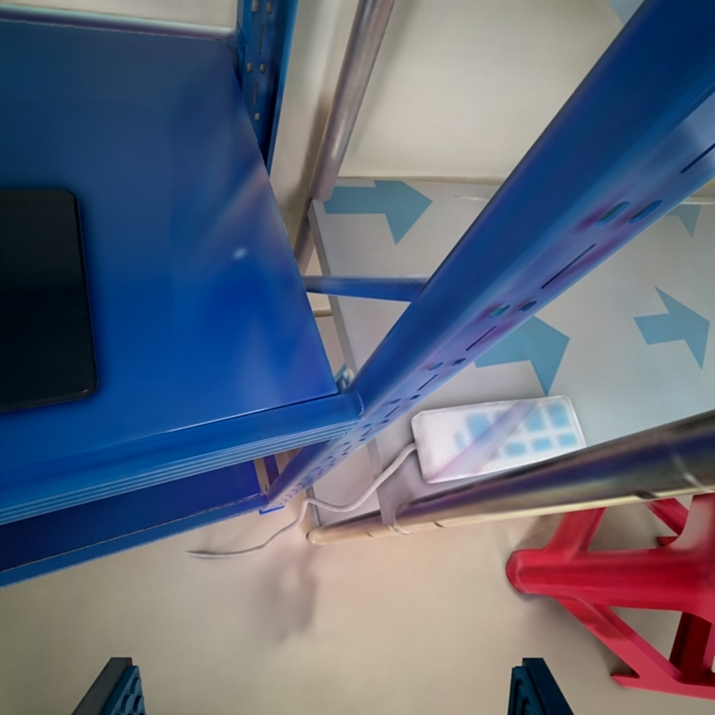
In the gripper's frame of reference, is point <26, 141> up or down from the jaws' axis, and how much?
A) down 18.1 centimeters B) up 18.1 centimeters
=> B)
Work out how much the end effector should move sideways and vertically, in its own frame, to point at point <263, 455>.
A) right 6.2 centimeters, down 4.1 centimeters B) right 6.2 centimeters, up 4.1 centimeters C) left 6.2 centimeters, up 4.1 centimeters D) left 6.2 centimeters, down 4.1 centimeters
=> D)
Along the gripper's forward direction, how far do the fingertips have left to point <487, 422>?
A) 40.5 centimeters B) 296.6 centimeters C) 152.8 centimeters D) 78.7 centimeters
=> A)
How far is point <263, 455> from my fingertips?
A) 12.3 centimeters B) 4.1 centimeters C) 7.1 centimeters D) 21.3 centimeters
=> D)
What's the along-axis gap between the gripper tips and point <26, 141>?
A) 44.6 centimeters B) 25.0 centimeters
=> B)
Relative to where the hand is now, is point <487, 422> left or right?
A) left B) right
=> B)
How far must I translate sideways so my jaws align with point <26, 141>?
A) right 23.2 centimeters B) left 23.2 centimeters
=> B)
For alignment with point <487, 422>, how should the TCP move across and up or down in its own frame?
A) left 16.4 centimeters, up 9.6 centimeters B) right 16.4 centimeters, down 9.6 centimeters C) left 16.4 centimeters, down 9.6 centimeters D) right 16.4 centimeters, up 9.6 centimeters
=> B)
